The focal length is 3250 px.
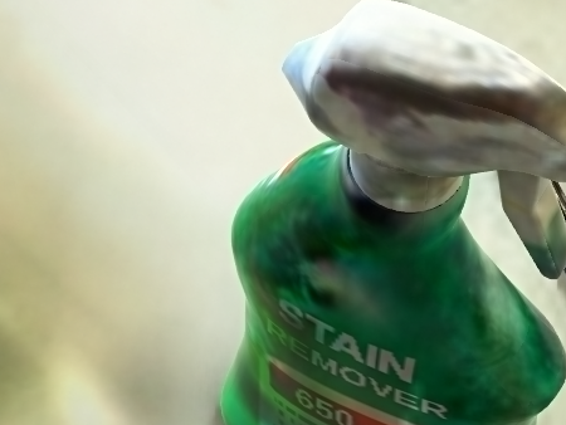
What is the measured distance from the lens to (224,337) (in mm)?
1152

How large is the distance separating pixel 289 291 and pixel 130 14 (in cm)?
23.8

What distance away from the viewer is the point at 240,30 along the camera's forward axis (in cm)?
121.4

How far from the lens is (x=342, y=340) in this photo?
1.013 m

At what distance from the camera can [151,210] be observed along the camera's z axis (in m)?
1.177

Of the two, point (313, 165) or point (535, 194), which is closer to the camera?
point (535, 194)

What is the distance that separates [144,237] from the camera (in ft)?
3.844

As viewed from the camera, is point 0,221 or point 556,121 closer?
point 556,121

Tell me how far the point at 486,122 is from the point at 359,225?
0.081 metres

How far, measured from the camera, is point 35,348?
3.772 feet

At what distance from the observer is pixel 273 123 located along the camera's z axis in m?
1.195

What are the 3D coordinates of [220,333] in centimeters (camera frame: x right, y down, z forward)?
(-2.2, 4.3, 115.2)

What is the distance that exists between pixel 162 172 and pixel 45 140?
4.5 cm

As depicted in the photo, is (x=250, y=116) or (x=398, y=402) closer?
(x=398, y=402)

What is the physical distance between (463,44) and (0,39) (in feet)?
1.150

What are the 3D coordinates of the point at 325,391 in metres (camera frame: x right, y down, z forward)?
(0.014, 0.058, 1.048)

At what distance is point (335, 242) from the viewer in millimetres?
975
